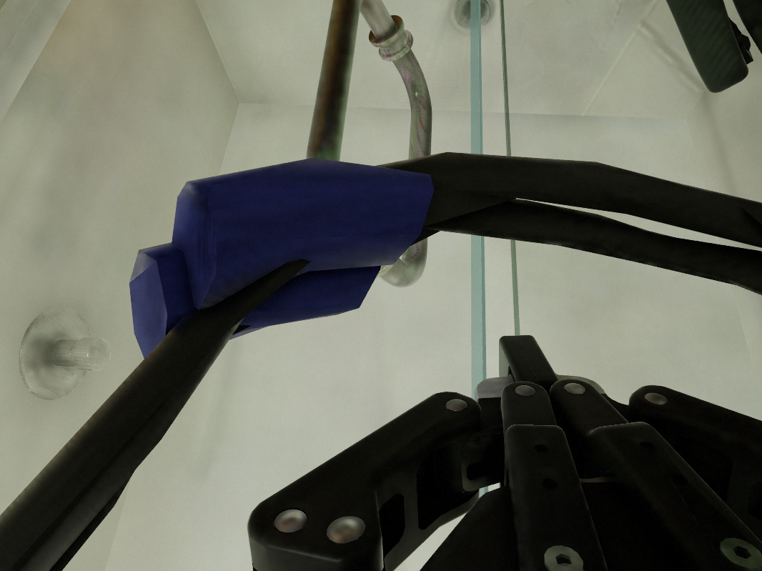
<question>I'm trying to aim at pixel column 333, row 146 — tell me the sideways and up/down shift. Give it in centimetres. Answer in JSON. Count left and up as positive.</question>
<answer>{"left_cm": 8.0, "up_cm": 7.0}</answer>
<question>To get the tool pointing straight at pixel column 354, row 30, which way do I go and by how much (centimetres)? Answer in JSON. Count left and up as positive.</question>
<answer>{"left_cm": 7.5, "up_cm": 14.2}</answer>
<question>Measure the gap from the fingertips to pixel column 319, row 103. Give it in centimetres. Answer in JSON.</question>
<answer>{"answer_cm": 19.8}</answer>
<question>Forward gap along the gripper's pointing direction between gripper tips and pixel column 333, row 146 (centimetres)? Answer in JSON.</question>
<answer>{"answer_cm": 12.9}</answer>
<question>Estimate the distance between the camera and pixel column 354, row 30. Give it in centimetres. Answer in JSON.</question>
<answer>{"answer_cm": 32.1}</answer>
